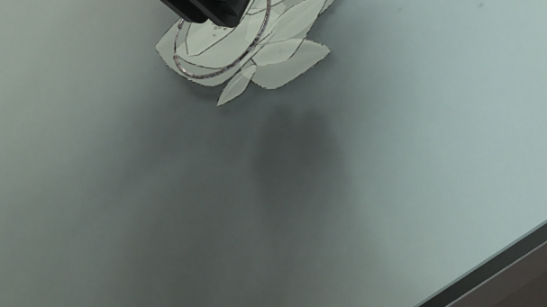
The camera sees the thin hoop bangle near column 175, row 57 at a depth of 66.6 cm.
The distance separating the thin hoop bangle near column 175, row 57 and point column 383, row 55 is roughly 10.7 cm.
The distance between the lens and point column 187, row 259 is 60.9 cm.
Measured in 3D, the distance from point column 64, row 155 to point column 329, row 153 is 15.0 cm.
